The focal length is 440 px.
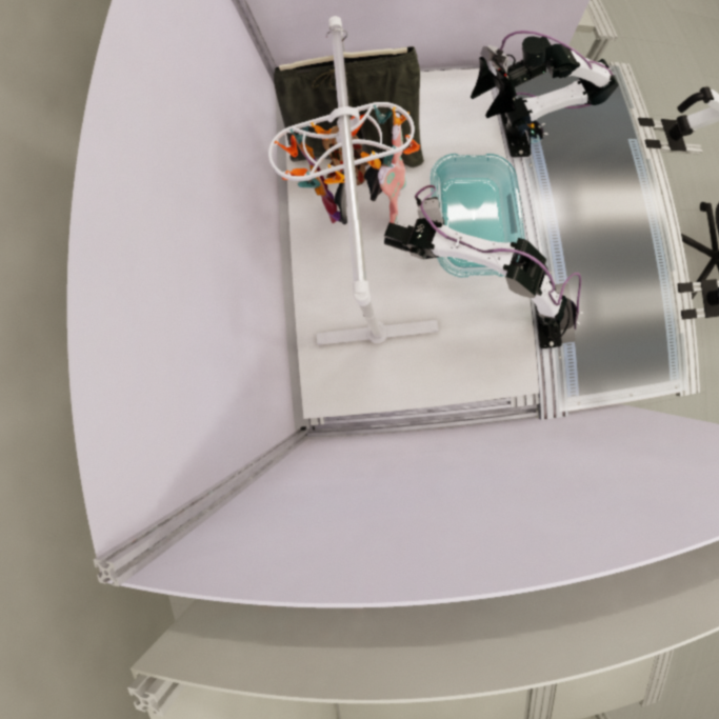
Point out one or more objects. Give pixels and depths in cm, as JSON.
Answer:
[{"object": "white clip hanger", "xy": [358, 120], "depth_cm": 72.8}, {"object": "metal clothes rail", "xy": [368, 333], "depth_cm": 127.0}]

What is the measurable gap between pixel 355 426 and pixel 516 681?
3.300 ft

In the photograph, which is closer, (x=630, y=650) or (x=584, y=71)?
(x=630, y=650)

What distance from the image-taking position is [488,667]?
404 millimetres

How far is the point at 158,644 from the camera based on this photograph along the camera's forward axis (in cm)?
46.7

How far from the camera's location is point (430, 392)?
127.9 centimetres

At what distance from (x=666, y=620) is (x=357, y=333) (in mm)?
1051

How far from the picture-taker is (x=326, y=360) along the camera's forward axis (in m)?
1.309

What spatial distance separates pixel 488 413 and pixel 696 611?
0.929 metres

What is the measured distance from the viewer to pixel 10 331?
132.0cm

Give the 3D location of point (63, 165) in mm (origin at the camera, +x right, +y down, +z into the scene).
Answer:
(-1388, -875, 1590)

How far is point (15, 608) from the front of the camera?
1104 mm

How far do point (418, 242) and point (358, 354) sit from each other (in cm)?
45.3

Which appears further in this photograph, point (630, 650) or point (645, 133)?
point (645, 133)

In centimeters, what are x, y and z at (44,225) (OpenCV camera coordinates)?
(-136.6, -55.1, 150.5)

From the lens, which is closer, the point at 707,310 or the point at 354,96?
the point at 354,96

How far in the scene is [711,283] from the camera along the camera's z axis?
116.5 centimetres

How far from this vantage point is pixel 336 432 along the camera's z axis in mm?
1342
